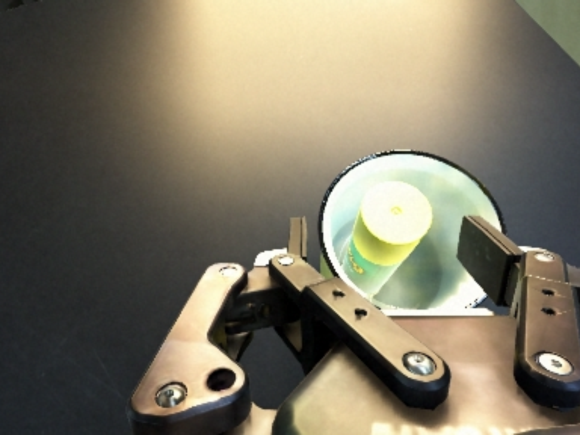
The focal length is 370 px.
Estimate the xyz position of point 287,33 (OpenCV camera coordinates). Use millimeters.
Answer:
(-3, -184, 372)

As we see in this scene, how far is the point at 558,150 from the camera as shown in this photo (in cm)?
30.9

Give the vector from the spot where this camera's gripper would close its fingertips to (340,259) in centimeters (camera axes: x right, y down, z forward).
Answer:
(-0.4, 2.4, 9.5)

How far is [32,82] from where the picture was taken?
0.358 metres

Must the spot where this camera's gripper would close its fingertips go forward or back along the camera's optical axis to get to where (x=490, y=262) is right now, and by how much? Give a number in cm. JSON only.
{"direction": "back", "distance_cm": 3.5}

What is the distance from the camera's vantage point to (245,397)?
75 mm

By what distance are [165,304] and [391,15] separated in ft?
1.140

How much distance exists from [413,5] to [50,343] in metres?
0.443

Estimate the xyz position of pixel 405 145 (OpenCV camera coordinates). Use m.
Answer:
(0.097, -0.061, 0.315)

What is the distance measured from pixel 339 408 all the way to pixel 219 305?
0.138ft

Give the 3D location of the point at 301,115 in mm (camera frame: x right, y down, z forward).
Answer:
(10, -91, 331)

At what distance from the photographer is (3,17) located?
39.6 centimetres

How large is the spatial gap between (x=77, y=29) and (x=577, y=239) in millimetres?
497

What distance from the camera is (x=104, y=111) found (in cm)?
34.0

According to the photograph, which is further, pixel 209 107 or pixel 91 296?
pixel 209 107

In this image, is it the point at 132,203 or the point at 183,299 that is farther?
the point at 132,203

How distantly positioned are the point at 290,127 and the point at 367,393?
277 mm

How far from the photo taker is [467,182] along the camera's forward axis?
0.206 metres

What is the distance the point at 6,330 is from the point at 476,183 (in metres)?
0.327

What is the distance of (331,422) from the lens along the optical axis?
2.72 inches

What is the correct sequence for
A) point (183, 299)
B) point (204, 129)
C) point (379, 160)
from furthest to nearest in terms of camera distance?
point (204, 129) > point (183, 299) > point (379, 160)

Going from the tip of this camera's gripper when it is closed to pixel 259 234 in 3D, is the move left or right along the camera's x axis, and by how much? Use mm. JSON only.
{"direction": "left", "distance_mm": 65}

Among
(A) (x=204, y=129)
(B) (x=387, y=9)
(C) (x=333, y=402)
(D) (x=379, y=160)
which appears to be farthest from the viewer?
(B) (x=387, y=9)

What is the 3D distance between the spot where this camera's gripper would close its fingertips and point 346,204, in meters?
0.064

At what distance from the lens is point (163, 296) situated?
0.270 m

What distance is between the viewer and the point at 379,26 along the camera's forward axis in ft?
1.219

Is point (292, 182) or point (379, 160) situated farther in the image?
point (292, 182)
